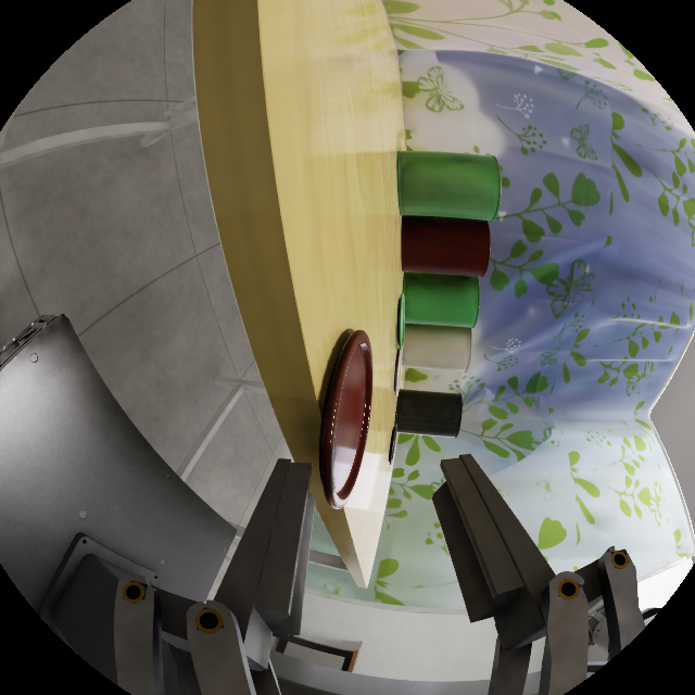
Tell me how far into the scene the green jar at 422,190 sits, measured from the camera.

I'd say 32.2 centimetres.

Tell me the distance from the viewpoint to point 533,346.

Around 66.4 centimetres.

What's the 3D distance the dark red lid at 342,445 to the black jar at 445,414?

Close to 48.1 centimetres.

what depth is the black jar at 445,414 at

Estimated at 54.8 centimetres.

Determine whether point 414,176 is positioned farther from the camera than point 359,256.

yes

